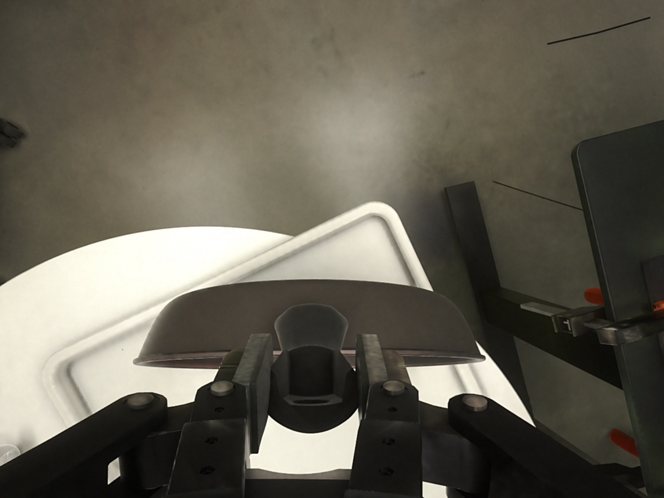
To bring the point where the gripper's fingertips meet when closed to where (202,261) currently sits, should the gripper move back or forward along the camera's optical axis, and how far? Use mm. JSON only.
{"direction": "forward", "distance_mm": 465}

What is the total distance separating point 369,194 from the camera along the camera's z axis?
53.72 inches

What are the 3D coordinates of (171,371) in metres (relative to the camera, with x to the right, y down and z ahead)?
(-0.192, 0.146, 0.641)

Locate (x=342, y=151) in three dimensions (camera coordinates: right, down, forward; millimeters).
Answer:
(27, -248, 1358)

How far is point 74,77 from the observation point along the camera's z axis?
1323 millimetres

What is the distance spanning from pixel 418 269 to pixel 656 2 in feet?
4.098

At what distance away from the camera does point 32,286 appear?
63.4 cm

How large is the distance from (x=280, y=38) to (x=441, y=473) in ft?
4.459

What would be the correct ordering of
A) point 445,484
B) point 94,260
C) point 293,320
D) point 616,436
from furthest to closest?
point 616,436 > point 94,260 > point 293,320 > point 445,484

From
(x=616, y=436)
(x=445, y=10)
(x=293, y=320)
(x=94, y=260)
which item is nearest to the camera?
(x=293, y=320)

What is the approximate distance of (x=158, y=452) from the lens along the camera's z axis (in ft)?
0.402

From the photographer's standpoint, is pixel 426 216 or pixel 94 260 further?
pixel 426 216

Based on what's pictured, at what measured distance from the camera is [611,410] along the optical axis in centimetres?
141.0

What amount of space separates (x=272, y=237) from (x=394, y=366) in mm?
498

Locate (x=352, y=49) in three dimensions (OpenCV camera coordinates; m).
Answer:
(0.052, -0.504, 1.352)

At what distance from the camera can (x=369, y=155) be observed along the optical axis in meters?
1.362

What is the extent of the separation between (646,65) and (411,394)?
157.4 centimetres

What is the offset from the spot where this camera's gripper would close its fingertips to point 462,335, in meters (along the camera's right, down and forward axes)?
(0.108, 0.030, 0.239)

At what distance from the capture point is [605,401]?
55.45 inches

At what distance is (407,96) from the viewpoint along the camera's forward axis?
1.362 m

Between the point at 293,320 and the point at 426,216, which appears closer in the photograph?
the point at 293,320

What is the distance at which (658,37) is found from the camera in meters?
1.386

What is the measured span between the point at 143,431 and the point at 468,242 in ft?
4.145

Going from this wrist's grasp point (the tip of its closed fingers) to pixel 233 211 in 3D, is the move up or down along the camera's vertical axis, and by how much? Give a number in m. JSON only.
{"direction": "up", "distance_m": 0.132}

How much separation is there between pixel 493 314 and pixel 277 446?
75.6 cm

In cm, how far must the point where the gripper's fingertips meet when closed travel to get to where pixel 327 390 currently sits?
2.1

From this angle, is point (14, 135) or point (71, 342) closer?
point (71, 342)
